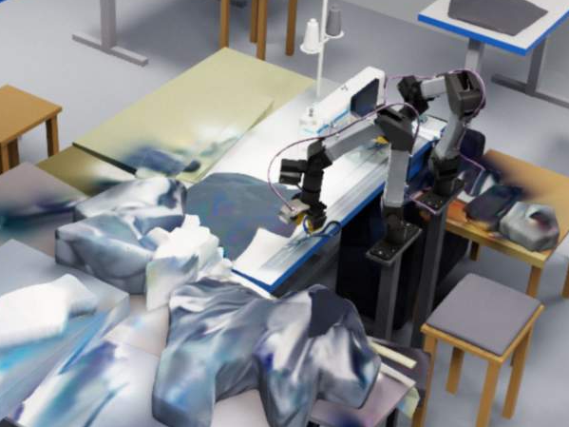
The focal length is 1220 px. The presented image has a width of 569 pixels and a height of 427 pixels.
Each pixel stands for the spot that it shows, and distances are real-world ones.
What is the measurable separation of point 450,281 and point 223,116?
1.124 meters

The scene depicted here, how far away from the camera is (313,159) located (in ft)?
11.250

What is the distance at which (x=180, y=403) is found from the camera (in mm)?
2961

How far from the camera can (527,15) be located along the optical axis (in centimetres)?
494.0

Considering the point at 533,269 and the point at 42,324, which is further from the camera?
the point at 533,269

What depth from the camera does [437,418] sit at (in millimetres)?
4045

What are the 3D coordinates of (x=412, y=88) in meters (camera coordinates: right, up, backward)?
(0.402, 0.391, -3.808)

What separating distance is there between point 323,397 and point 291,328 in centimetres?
19.3

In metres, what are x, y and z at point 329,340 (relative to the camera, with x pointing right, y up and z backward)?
(0.115, -0.327, -3.121)

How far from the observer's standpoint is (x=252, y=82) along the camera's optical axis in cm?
444.1

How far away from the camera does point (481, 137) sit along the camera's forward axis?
4.439m

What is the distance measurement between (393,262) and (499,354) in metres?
0.416

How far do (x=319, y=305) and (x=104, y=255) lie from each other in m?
0.598

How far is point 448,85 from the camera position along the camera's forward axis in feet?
11.826

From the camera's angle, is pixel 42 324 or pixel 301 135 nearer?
pixel 42 324

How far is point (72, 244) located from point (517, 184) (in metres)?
1.752

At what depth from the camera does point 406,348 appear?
364.5 cm

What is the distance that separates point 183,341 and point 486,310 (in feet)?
3.478

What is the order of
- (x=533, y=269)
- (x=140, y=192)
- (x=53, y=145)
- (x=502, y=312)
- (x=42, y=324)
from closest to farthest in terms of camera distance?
1. (x=42, y=324)
2. (x=140, y=192)
3. (x=502, y=312)
4. (x=533, y=269)
5. (x=53, y=145)

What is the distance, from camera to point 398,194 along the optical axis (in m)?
3.506

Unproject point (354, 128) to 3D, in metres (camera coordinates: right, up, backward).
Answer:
(0.197, 0.237, -3.404)

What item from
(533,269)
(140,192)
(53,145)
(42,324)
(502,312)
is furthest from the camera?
(53,145)

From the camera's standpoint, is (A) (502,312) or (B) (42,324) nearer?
(B) (42,324)
